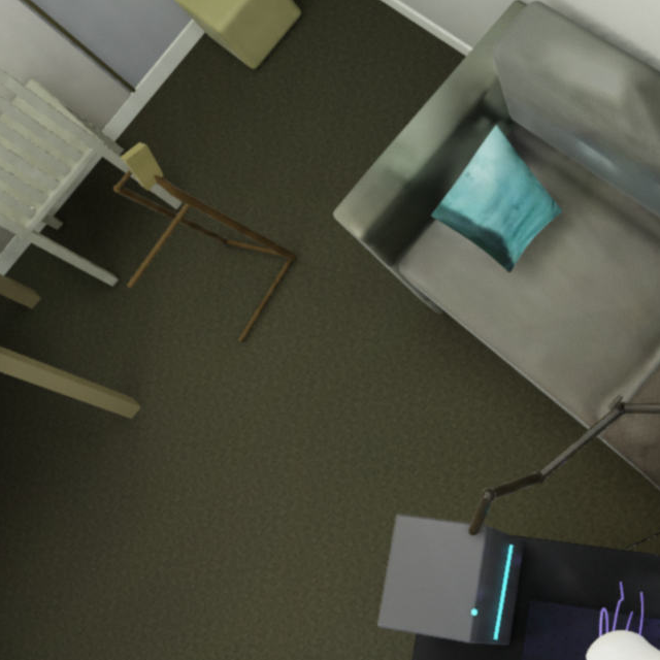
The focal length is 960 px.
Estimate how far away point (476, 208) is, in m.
2.32
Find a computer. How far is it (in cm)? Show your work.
Position in the image: (432, 578)
Opposite edges: (442, 638), (459, 521)
Size in the image = √((459 - 442)² + (638 - 521)²) = 118 px
Real size ≈ 21.1 cm
Distance = focal length × real size / size in the image = 960 × 21.1 / 118 = 171.7 cm
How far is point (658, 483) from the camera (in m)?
2.23
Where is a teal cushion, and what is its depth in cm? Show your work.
Position in the image: (513, 196)
Opposite edges: (464, 170), (542, 227)
Size in the image = √((542 - 464)² + (227 - 170)²) = 97 px
Real size ≈ 23.8 cm
Distance = focal length × real size / size in the image = 960 × 23.8 / 97 = 235.5 cm
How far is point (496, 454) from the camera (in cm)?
284.9
